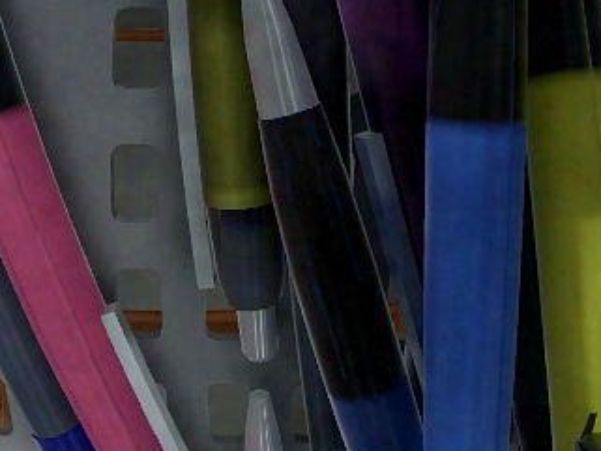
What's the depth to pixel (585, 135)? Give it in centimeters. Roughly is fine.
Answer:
7
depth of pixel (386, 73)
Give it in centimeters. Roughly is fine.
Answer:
8
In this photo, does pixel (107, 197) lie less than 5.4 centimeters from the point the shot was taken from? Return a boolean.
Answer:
False
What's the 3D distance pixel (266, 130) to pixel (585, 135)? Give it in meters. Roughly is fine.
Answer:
0.04
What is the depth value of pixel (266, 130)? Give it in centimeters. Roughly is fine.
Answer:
8
